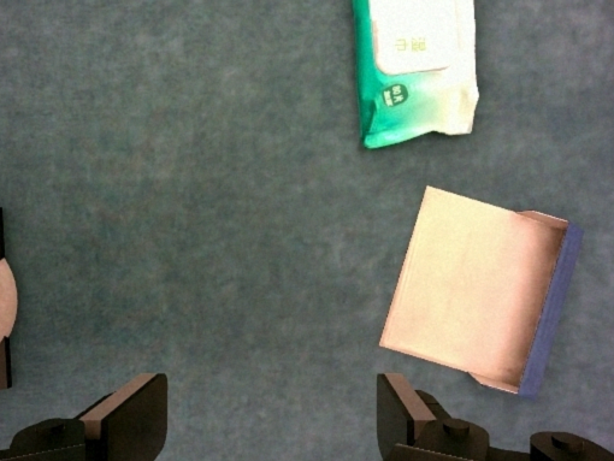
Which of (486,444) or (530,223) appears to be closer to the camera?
(486,444)

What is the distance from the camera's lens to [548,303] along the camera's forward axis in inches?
14.28

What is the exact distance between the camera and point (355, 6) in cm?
38.9

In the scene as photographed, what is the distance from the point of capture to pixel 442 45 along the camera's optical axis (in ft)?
1.189

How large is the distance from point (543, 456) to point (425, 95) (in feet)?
1.127

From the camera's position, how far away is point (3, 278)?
0.388 m

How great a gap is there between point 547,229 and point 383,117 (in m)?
0.188

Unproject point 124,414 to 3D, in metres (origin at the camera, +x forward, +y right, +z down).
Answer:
(0.098, -0.042, 0.043)

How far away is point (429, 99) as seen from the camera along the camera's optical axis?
14.68 inches

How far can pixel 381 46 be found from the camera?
36.3 cm

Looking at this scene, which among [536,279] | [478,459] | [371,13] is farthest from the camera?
[536,279]

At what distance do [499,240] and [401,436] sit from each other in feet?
1.126

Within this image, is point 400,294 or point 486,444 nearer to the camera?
point 486,444

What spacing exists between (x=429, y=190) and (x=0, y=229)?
1.334 ft

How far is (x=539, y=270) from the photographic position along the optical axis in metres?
0.395

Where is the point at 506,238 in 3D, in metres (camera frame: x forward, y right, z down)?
(0.396, 0.188, 0.008)

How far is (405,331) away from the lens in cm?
39.4

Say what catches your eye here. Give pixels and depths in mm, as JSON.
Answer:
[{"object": "open box", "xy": [450, 309], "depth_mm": 394}, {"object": "wet wipes pack", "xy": [427, 86], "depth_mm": 369}]
